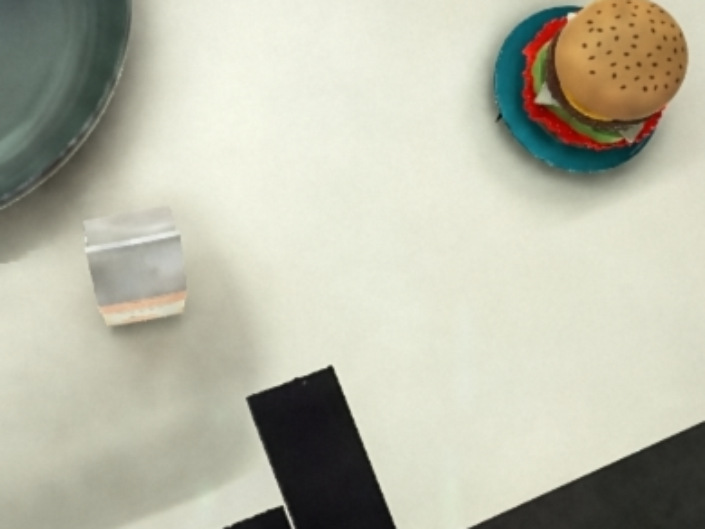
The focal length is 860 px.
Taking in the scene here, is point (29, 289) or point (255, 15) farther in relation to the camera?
point (255, 15)

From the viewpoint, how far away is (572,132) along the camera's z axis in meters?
0.49

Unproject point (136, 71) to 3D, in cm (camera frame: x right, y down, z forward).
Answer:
(-11.9, -10.6, 46.7)

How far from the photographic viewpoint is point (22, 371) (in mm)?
422

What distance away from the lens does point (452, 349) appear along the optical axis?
0.48 m

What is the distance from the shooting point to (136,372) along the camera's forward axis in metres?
0.43

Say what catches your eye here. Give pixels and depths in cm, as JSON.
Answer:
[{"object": "toy burger", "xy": [586, 103], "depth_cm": 46.2}, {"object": "orange juice carton", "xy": [132, 264], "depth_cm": 35.3}]

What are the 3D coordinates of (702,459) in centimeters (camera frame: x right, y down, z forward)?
(51.4, 29.2, 134.9)

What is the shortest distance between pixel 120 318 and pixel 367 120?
18.1cm

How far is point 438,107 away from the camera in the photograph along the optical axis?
1.648 ft

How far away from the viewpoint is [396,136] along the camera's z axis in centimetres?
49.3

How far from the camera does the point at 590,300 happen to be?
1.637 ft

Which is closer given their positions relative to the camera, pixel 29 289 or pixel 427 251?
pixel 29 289

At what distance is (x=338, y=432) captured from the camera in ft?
1.48

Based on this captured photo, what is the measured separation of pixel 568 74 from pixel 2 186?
295 mm

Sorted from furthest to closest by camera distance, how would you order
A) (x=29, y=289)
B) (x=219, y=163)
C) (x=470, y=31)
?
(x=470, y=31)
(x=219, y=163)
(x=29, y=289)

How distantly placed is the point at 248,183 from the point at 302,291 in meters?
0.07
